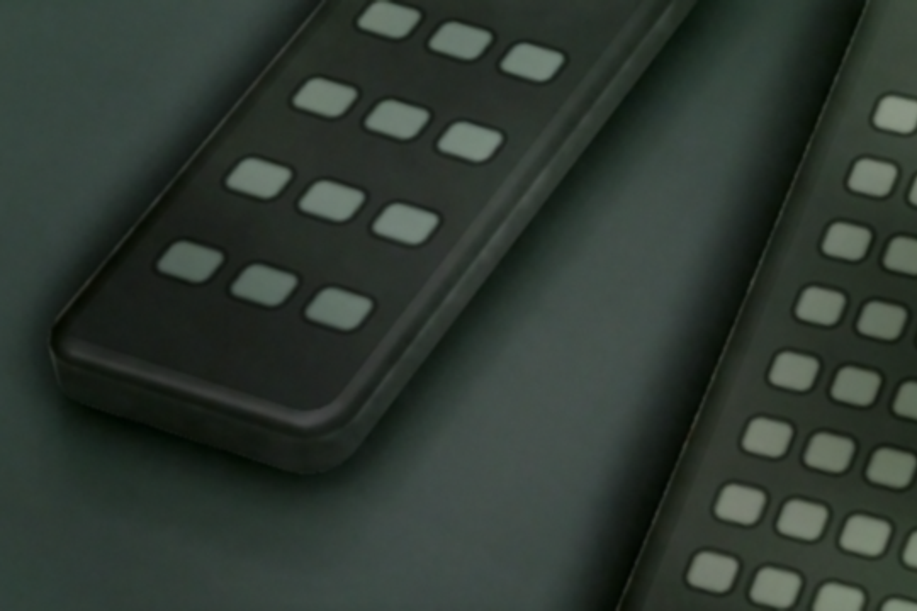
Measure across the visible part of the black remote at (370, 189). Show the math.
Actual span ≈ 4.3 cm
Endpoints: (244, 93), (487, 278)
Span in pixels = sqrt((487 - 244)^2 + (278 - 93)^2) = 305 px
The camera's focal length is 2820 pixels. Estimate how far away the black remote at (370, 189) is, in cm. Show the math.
Depth = focal length * actual span / span in pixels = 2820 * 4.3 / 305 = 39.8 cm
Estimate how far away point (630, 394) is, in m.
0.404
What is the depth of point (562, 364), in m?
0.405
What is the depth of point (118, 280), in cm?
38.4
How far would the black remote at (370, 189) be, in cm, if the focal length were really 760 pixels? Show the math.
Depth = focal length * actual span / span in pixels = 760 * 4.3 / 305 = 10.7 cm
